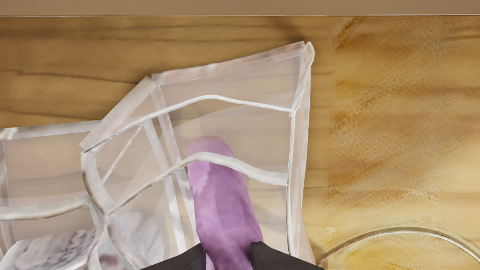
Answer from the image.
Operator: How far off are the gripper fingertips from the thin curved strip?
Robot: 16.8cm.
